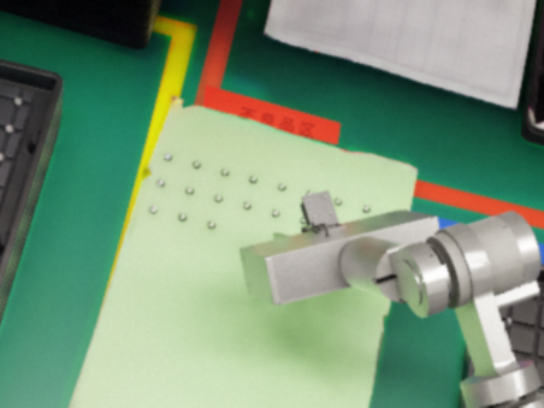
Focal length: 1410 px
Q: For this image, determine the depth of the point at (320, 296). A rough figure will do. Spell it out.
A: one hundred forty-four centimetres
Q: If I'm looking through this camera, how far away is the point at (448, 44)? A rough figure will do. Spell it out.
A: one hundred fifty-eight centimetres
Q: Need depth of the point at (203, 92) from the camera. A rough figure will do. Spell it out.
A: one hundred fifty-three centimetres
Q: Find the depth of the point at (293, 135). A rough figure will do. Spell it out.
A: one hundred fifty-two centimetres
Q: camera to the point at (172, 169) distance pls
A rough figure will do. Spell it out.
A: one hundred forty-eight centimetres
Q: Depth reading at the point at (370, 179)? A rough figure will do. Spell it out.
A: one hundred fifty-one centimetres
